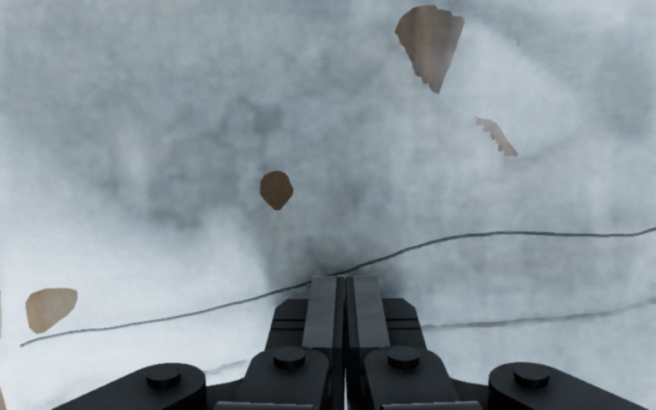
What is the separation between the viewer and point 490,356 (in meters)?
0.164

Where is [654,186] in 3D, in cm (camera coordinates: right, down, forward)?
(6.8, -0.4, 15.9)

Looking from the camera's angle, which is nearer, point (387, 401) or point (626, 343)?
point (387, 401)

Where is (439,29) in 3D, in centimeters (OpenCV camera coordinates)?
(2.3, -3.6, 15.4)

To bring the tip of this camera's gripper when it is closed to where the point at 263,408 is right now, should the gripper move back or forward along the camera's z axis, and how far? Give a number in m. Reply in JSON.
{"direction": "back", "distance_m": 0.062}

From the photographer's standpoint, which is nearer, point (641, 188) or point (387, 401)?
point (387, 401)

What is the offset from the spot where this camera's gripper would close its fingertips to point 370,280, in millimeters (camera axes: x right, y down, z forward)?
(5, -11, -2)

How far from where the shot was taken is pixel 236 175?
161 millimetres

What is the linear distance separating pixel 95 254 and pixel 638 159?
11.6cm

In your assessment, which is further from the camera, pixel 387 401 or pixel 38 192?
pixel 38 192

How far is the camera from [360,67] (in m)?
0.153

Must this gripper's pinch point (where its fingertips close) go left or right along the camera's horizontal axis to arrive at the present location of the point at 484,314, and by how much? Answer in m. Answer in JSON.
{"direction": "right", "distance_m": 0.030}

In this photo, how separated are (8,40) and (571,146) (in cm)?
11.7

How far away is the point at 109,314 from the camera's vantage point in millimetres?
171

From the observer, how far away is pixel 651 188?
159 millimetres

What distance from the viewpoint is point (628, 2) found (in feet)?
0.456

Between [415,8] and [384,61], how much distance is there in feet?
0.040

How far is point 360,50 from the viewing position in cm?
15.3

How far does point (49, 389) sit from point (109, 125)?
0.068 m

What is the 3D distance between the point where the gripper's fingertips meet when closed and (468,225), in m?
0.034

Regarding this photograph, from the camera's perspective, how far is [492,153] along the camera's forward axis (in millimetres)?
159

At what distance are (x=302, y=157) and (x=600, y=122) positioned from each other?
0.062 m

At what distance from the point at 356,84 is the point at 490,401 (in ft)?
0.234

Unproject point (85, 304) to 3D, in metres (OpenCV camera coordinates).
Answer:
(-0.055, 0.023, 0.173)

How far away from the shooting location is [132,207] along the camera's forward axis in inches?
6.30
